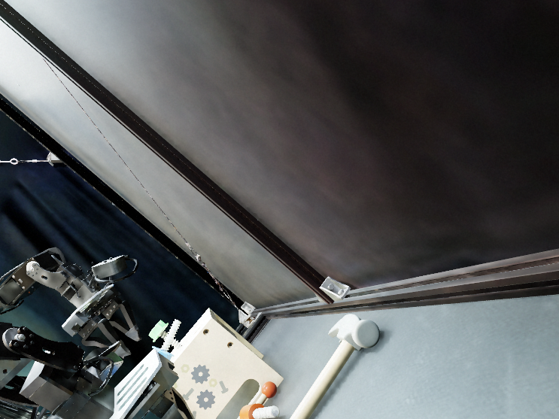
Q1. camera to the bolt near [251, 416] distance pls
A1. 21.6 inches

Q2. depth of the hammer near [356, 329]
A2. 17.4 inches

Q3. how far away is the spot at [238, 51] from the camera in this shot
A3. 13.7 inches

